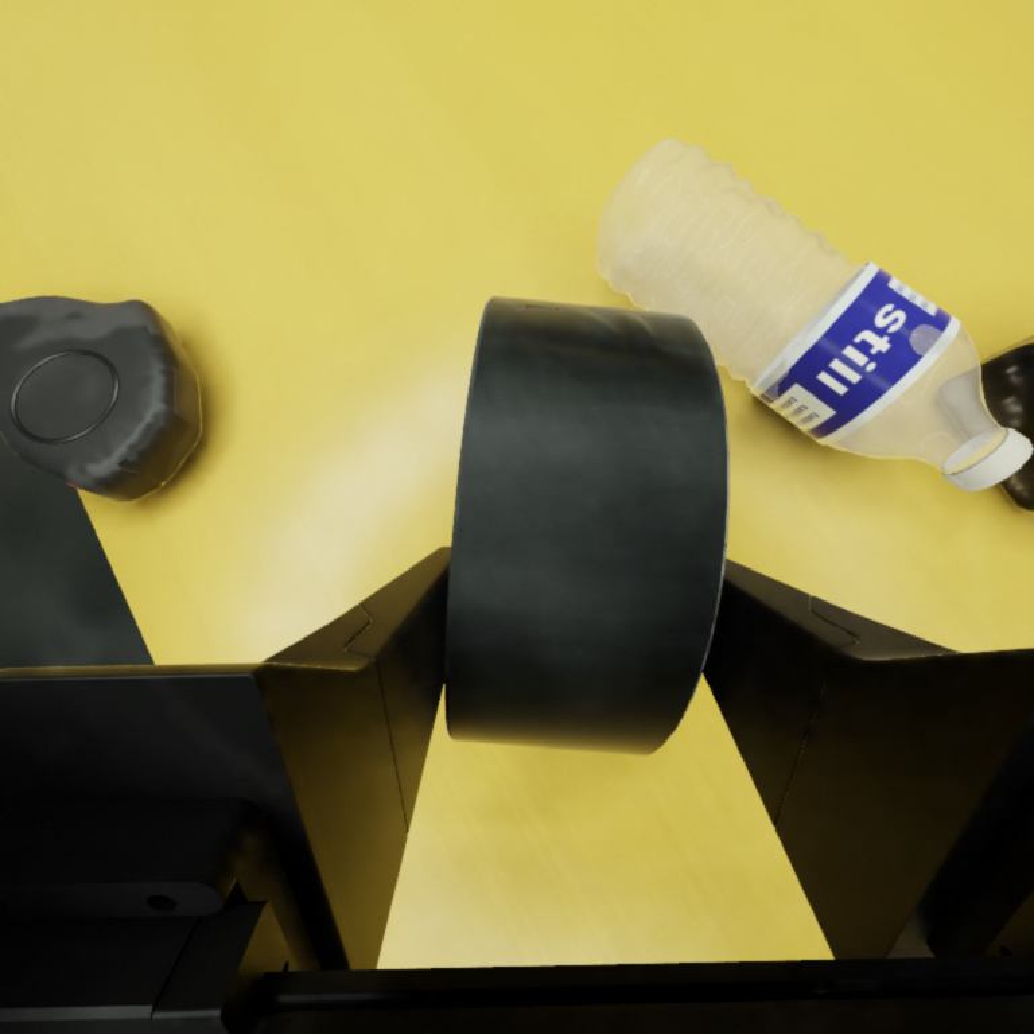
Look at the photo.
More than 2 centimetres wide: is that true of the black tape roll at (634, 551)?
yes
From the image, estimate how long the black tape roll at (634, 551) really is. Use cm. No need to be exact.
Probably 10 centimetres.
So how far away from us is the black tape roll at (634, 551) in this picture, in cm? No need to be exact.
I'd estimate 8 centimetres.
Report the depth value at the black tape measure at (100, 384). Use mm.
I'd estimate 201 millimetres.
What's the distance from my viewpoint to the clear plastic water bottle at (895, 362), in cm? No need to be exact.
Around 17 centimetres.
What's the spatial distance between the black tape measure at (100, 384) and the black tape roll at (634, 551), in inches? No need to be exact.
Straight line: 10 inches.
